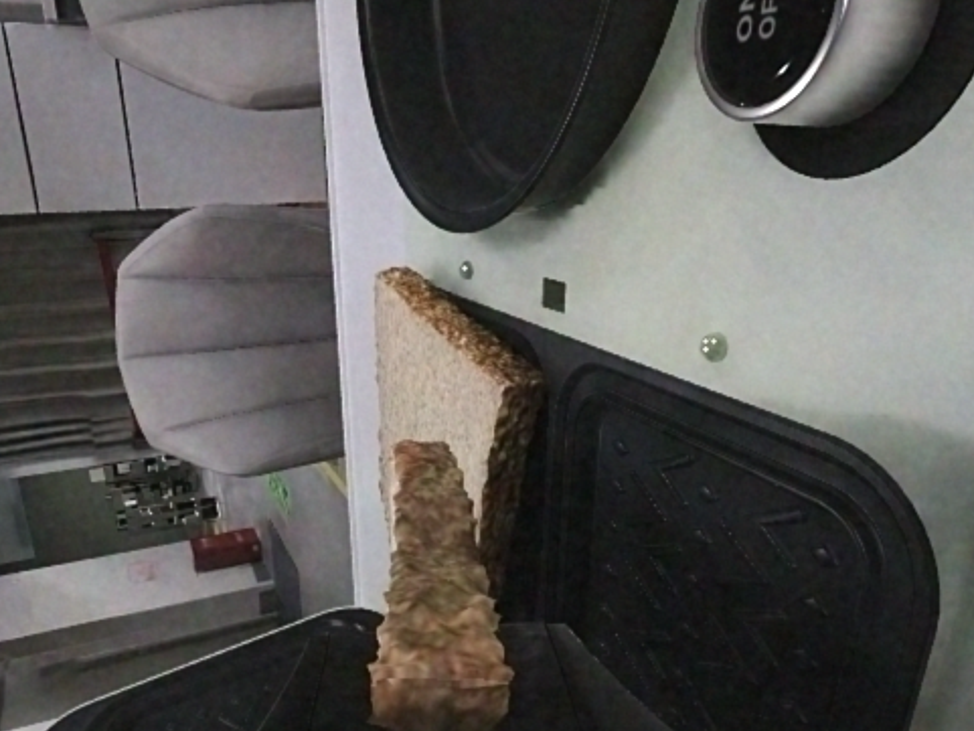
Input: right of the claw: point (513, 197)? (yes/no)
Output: yes
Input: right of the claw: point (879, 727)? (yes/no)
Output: yes
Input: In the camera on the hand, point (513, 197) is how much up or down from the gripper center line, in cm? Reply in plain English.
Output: I'd say 6.7 cm up.
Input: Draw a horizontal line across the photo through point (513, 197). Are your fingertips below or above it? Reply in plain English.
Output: The fingertips appear below point (513, 197) in the photo.
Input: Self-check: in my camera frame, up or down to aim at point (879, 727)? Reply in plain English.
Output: Down, in the image.
